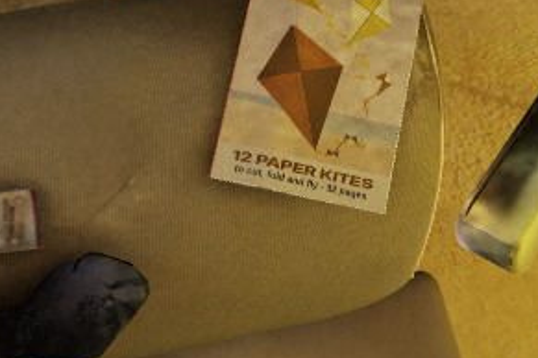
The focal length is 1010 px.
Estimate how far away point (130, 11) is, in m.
0.898
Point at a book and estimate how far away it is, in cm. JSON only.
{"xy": [305, 61], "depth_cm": 87.7}
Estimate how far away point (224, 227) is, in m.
0.876
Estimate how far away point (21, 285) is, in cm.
86.0
